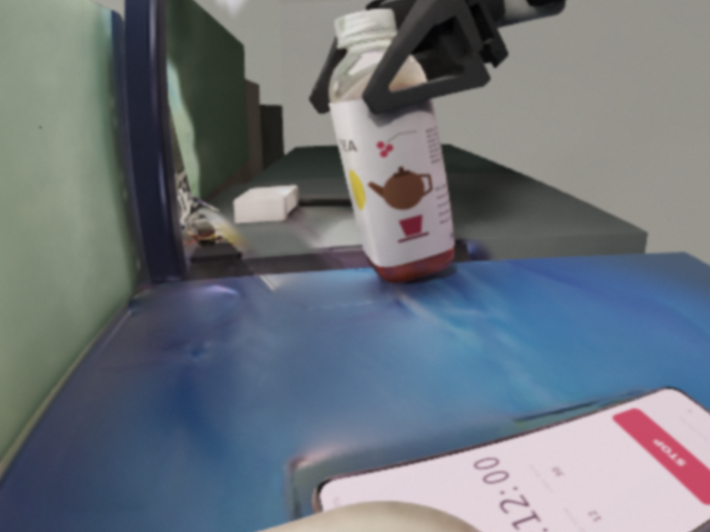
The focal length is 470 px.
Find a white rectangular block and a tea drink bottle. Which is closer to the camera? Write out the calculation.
White rectangular block: at (277, 210), depth ≈ 49.3 cm
Tea drink bottle: at (399, 161), depth ≈ 27.5 cm
Depths: 27.5 < 49.3
Closer to the camera: tea drink bottle
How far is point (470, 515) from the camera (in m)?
0.124
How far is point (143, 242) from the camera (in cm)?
33.6
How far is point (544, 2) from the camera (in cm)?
28.8
